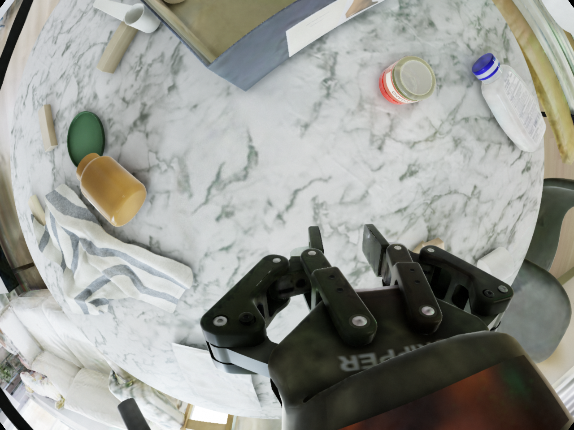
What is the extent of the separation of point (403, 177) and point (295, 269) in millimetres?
203

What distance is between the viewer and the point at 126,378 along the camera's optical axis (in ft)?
2.691

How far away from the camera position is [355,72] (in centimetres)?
22.3

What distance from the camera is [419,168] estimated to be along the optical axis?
253mm

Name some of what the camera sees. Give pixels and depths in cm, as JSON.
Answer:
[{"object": "container", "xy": [404, 76], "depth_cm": 17.8}, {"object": "bottle", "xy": [506, 82], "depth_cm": 17.1}, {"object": "striped cloth", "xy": [68, 237], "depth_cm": 26.8}, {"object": "wooden block", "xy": [118, 43], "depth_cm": 19.3}, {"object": "white rectangular sheet", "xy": [241, 387], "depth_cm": 39.3}]

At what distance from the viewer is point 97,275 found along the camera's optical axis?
11.59 inches

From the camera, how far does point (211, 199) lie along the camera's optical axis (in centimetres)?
27.7

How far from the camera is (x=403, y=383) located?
0.032 m

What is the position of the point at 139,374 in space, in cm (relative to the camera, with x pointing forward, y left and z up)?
(43.5, 36.5, -39.4)

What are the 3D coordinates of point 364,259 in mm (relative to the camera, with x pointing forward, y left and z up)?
(294, -98, -56)

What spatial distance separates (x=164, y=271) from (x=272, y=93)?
0.264 metres

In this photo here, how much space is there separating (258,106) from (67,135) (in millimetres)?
299

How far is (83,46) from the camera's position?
0.206 meters

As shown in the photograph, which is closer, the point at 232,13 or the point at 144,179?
the point at 232,13

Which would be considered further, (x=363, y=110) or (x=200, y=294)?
(x=200, y=294)

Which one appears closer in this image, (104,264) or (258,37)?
(258,37)

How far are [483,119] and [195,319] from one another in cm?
50.5

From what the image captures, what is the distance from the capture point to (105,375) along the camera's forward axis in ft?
3.608
